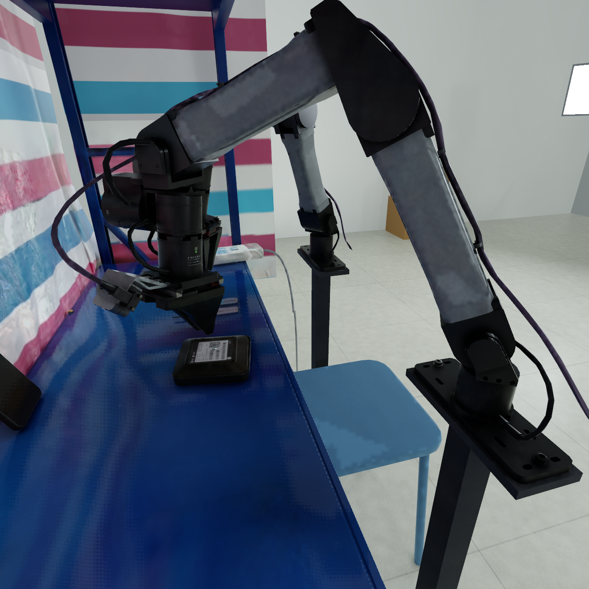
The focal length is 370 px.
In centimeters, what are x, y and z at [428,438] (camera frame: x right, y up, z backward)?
(29.1, -31.4, -79.5)

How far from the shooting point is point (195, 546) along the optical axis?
332 millimetres

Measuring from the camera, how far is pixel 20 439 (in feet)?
1.484

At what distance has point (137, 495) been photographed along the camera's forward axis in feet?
1.247

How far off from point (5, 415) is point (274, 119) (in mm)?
474

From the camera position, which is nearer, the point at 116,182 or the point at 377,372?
the point at 116,182

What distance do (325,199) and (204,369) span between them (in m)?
0.537

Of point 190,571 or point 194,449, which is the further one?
point 194,449

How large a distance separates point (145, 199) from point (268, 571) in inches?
16.63

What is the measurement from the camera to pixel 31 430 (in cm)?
46.4

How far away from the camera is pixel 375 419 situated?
2.790 feet

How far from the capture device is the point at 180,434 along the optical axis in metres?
0.455

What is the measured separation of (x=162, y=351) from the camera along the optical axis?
0.625 meters

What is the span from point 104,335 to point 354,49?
61.6 centimetres

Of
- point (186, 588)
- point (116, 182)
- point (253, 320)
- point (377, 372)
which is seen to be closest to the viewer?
point (186, 588)

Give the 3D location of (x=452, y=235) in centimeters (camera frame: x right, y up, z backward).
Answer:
(15.7, 5.8, -36.2)

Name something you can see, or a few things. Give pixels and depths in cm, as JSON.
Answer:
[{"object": "white power strip", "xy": [252, 253], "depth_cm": 104.2}, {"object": "black router body shell", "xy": [179, 380], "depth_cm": 53.3}]

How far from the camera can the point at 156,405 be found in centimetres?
50.4
